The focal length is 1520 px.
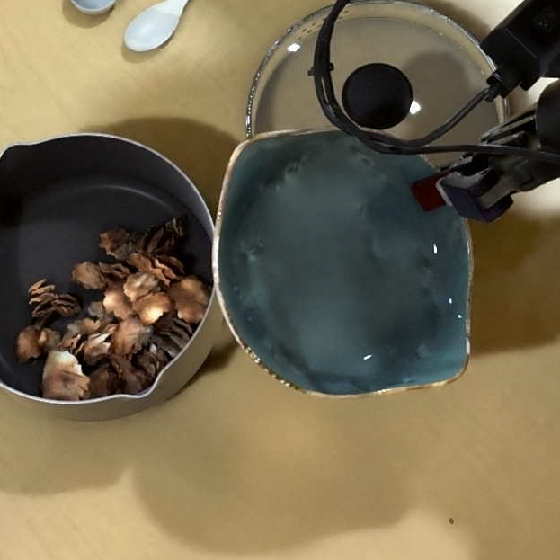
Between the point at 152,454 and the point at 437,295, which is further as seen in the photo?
the point at 152,454

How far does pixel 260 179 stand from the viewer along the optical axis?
39.77 inches

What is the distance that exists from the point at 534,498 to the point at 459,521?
5.8cm

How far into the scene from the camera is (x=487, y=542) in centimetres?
113.2

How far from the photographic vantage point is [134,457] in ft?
3.808

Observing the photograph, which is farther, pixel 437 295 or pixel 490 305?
pixel 490 305

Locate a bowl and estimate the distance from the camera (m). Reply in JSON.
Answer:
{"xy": [386, 317], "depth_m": 1.052}

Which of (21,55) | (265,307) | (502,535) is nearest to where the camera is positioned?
(265,307)

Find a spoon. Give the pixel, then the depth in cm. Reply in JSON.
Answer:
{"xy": [137, 33], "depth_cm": 124.5}

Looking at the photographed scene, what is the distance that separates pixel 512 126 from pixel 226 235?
20.2 cm

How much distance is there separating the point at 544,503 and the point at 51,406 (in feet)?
1.214

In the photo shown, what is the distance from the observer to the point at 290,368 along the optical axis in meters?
1.024

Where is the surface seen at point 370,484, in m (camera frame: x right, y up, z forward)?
(0.068, -0.153, 1.147)

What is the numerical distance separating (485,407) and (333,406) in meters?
0.116

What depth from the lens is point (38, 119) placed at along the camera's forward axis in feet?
4.053

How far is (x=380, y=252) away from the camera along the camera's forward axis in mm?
1048

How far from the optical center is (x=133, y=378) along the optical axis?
1154mm

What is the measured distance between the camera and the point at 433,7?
1.244m

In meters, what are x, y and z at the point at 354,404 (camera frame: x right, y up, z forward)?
(0.057, -0.094, 1.163)
